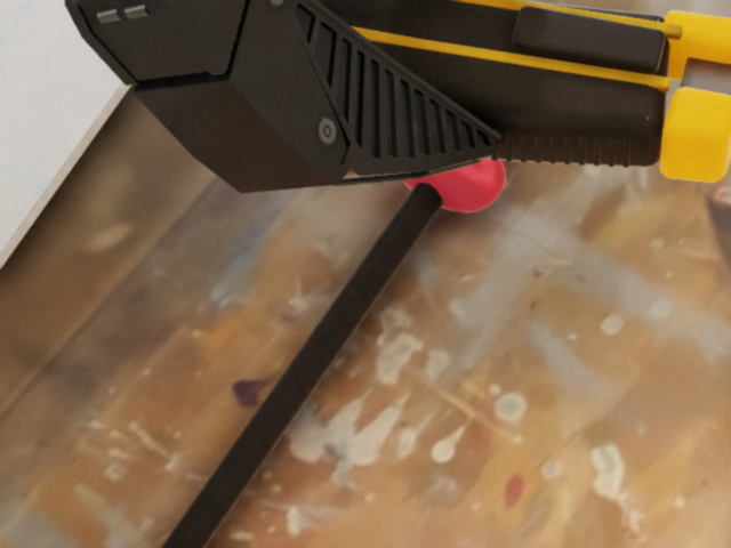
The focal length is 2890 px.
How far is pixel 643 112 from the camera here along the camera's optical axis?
1.892ft

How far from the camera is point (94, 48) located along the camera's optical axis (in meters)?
0.525

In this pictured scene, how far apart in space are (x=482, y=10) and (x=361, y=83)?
0.180 feet

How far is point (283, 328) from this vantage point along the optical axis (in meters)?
0.640

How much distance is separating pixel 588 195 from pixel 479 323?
0.042 meters

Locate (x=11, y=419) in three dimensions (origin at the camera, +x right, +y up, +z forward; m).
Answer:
(-0.077, -0.032, 0.631)

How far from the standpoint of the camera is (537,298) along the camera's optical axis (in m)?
0.642

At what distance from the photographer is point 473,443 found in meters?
0.624

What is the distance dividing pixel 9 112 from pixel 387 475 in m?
0.121

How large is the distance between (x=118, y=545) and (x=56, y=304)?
6.2cm

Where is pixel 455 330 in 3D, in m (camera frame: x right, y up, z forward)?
(0.020, -0.012, 0.638)

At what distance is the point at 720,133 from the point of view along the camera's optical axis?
0.573m

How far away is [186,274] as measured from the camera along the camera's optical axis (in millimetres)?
648

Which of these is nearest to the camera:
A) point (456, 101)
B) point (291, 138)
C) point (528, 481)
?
point (291, 138)

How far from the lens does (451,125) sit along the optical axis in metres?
0.566

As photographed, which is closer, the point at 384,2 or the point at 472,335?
the point at 384,2

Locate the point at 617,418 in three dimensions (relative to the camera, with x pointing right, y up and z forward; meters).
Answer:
(0.055, -0.031, 0.626)

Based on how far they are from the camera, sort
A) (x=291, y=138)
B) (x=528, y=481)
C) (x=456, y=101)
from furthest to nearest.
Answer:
(x=528, y=481) > (x=456, y=101) > (x=291, y=138)

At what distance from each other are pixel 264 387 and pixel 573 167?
0.293 feet

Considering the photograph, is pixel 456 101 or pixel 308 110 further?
pixel 456 101

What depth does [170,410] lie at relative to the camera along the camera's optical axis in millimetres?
631

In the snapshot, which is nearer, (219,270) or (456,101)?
(456,101)

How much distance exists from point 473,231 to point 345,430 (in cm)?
5.8
